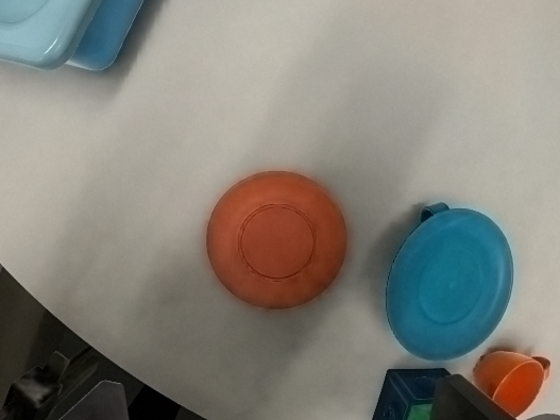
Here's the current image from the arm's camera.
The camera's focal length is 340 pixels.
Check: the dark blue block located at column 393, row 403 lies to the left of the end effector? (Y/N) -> N.
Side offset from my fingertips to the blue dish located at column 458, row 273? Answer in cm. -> Right 11.5 cm.
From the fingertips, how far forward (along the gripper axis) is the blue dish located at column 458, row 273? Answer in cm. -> 9.9 cm.
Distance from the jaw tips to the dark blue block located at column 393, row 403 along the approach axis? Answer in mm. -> 121 mm.
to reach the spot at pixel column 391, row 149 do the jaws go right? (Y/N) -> Y.
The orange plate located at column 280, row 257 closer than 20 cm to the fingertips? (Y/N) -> Y.
